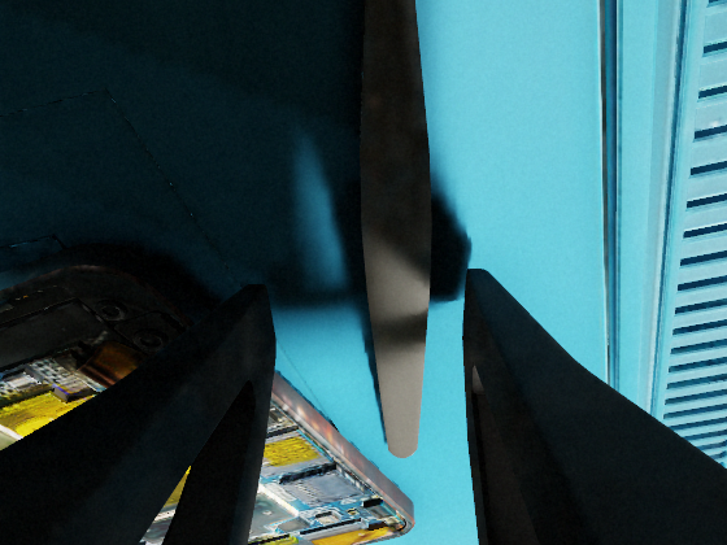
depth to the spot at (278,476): 13.6 cm
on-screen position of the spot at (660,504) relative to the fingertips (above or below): below
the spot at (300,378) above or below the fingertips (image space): below
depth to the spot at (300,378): 12.0 cm
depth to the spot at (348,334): 10.9 cm
